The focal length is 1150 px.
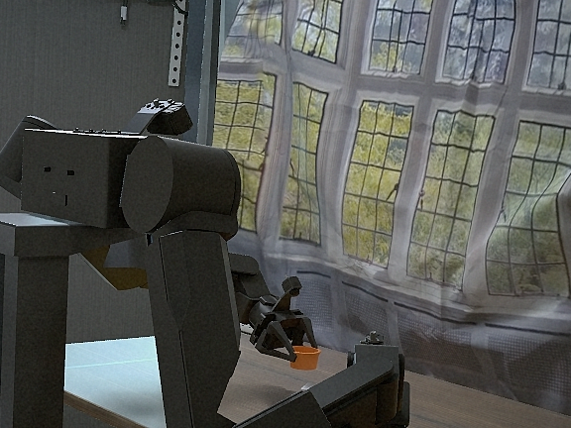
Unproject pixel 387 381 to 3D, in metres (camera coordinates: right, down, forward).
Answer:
(0.126, 0.208, 1.416)

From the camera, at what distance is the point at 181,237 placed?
1349mm

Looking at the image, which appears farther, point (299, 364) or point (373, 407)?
point (299, 364)

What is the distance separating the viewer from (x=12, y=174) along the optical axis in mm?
1679

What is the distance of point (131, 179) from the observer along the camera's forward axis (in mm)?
1431

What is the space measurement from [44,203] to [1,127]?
222.4cm

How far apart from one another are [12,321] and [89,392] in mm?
709

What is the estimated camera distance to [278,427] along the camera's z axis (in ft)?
4.190

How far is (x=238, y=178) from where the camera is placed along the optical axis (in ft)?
4.645

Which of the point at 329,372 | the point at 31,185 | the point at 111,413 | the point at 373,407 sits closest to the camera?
the point at 373,407

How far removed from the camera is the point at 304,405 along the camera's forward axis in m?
1.308

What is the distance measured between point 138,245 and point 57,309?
1.819ft

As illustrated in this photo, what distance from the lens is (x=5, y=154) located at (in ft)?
5.583

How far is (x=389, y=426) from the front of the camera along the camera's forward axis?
155.1 centimetres

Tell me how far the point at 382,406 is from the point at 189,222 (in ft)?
1.092

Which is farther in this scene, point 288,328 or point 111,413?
point 288,328

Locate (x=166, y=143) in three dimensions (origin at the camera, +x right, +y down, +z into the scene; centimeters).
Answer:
(-14.3, -8.5, 137.7)
